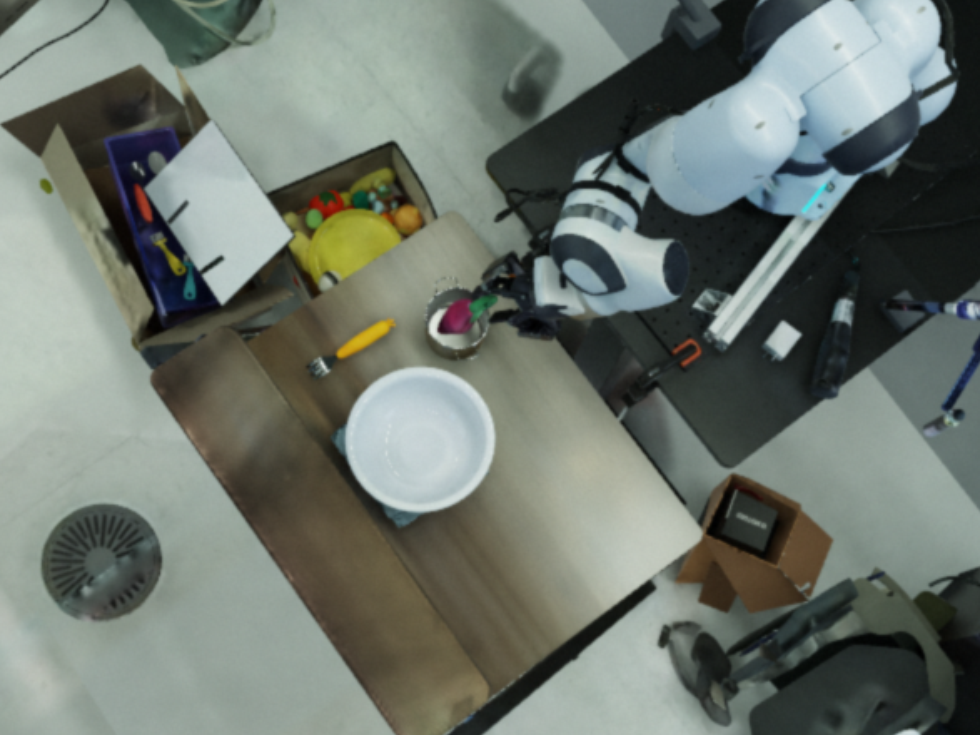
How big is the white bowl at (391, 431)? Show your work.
Real span: about 20.7 cm
Opposite edges: (346, 440), (493, 440)
Apparent span = 493 - 346 = 147 px
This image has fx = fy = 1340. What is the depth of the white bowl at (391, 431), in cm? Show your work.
Depth = focal length * real span / apparent span = 1340 * 20.7 / 147 = 188.7 cm
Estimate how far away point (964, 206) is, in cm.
209.9
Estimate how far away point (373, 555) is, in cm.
179.5
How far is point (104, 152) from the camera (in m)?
2.724
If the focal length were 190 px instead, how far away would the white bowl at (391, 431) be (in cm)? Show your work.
Depth = focal length * real span / apparent span = 190 * 20.7 / 147 = 26.8 cm
